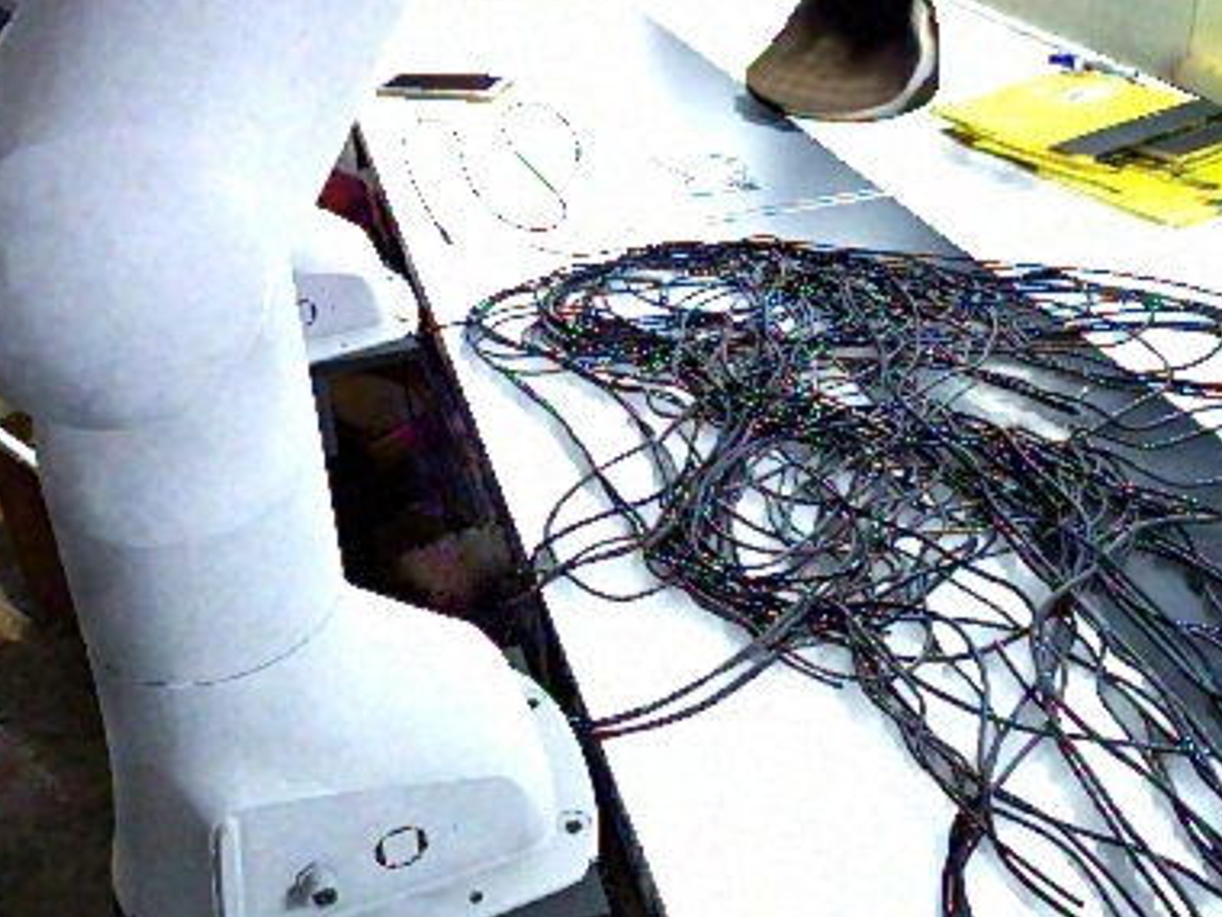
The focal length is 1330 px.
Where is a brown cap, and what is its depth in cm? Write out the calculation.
Position in the image: (847, 69)
Endpoints: (768, 43), (941, 43)
Size in the image = 941 - 768 = 173 px
Physical size: about 18.7 cm
Depth = focal length * physical size / size in the image = 1330 * 18.7 / 173 = 143.8 cm
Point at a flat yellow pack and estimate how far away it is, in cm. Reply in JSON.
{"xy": [1098, 127], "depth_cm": 117.9}
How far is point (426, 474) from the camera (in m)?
1.55
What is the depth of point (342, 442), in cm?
155.7
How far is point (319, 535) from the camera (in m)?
0.53
